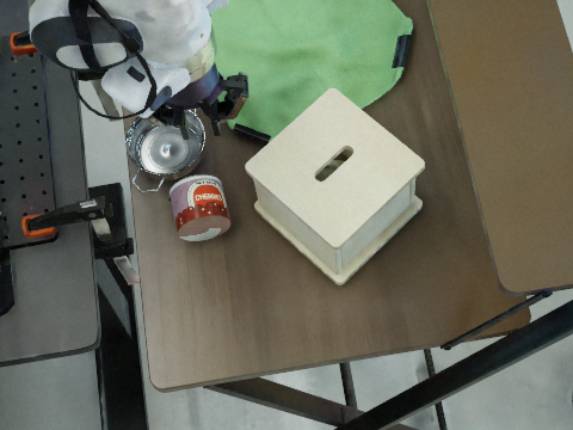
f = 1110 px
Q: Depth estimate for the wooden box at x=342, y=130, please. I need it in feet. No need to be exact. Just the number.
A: 4
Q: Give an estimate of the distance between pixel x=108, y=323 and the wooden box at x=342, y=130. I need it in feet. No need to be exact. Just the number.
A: 3
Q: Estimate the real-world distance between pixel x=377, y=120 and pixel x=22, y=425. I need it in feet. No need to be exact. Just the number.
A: 3
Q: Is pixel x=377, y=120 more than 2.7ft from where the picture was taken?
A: Yep
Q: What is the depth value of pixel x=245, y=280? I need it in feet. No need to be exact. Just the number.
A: 4
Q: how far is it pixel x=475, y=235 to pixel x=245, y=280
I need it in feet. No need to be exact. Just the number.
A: 1
